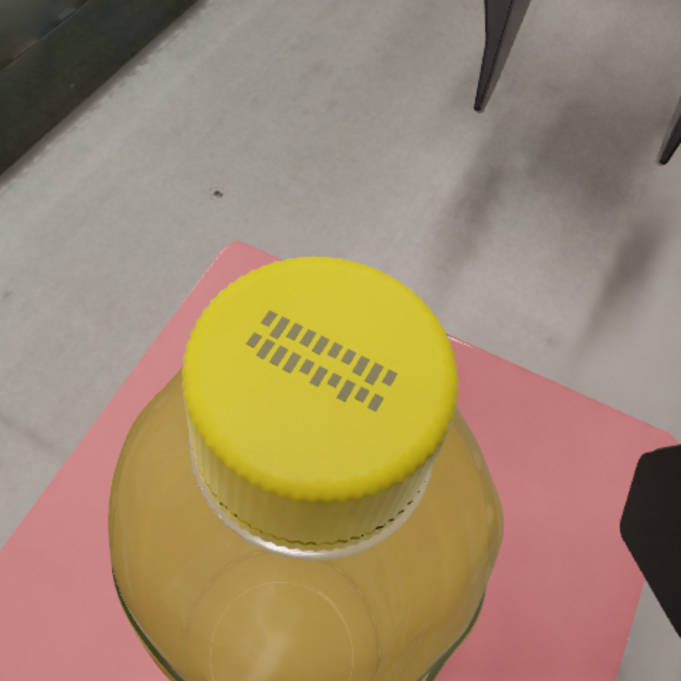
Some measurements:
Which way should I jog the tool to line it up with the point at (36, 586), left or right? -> Left.
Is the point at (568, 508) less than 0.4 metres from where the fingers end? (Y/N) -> Y.
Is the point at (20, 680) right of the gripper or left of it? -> Left.
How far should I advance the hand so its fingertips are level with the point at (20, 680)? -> 0.109 metres.
